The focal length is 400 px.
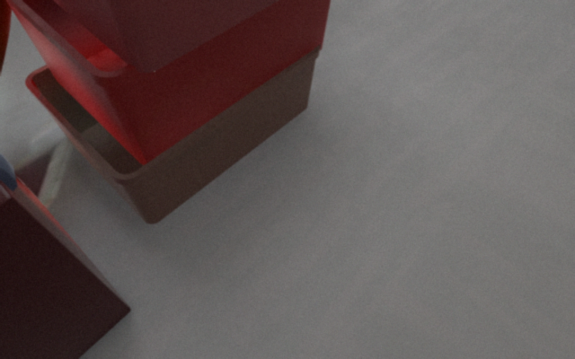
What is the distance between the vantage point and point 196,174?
58.5 centimetres

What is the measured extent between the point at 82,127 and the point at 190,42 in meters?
0.375

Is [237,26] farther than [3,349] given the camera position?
Yes

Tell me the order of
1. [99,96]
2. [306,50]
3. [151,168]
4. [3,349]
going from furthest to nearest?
[306,50] → [151,168] → [99,96] → [3,349]

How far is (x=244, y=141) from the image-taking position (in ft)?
2.072

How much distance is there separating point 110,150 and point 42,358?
0.334 metres

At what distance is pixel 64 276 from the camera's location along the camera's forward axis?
14.58 inches

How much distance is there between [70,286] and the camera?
387mm

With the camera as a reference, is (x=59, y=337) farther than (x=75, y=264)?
Yes

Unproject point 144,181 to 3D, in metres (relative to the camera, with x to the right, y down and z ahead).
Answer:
(-0.179, 0.003, 0.500)

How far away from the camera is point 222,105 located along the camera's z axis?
0.531m

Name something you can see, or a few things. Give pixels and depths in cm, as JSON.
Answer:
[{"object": "basket", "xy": [197, 163], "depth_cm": 56.8}]

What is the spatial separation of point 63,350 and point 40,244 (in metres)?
0.197

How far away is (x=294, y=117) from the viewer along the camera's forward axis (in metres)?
0.713

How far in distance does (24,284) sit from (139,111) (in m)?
0.194

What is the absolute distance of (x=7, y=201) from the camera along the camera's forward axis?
27.4cm

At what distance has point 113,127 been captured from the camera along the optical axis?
483 millimetres

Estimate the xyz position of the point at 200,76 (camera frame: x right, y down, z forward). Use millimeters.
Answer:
(-100, -119, 461)
